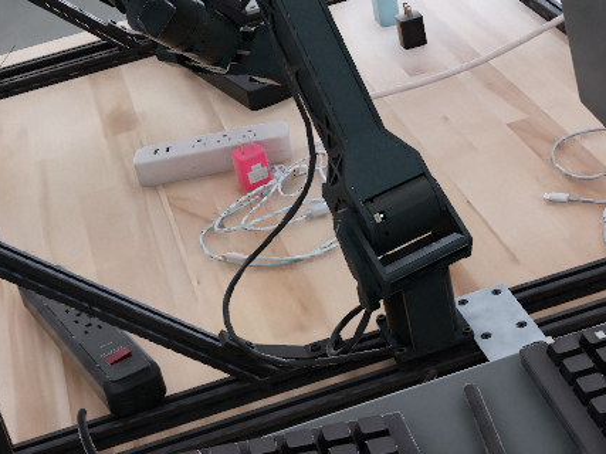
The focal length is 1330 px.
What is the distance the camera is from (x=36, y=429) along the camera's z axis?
3.671 ft

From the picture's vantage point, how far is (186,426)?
1079 mm

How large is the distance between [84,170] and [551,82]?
548mm

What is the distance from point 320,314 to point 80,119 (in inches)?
24.91

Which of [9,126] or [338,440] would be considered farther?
[9,126]

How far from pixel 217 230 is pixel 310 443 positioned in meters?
0.686

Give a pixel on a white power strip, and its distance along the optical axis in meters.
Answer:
(270,136), 1.456 meters

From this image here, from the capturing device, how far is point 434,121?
1478mm

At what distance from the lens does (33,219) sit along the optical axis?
147.3cm

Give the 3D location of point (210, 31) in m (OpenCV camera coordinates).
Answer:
(-0.093, -0.196, 1.335)

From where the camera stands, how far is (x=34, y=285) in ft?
3.263

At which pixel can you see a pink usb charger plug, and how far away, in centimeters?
[256, 163], 141.0 centimeters

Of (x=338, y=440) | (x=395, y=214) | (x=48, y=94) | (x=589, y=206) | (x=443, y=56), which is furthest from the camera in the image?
(x=48, y=94)

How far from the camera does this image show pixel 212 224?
136.5 cm

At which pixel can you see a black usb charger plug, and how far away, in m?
(412,31), 1.663 m

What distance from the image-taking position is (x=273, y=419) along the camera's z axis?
103.1cm

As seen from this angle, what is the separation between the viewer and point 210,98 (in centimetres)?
166.9

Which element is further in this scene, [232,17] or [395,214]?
[232,17]

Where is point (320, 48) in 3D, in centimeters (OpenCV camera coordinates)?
(1.3, -13.7, 102.6)

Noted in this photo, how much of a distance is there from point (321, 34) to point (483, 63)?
0.564 meters
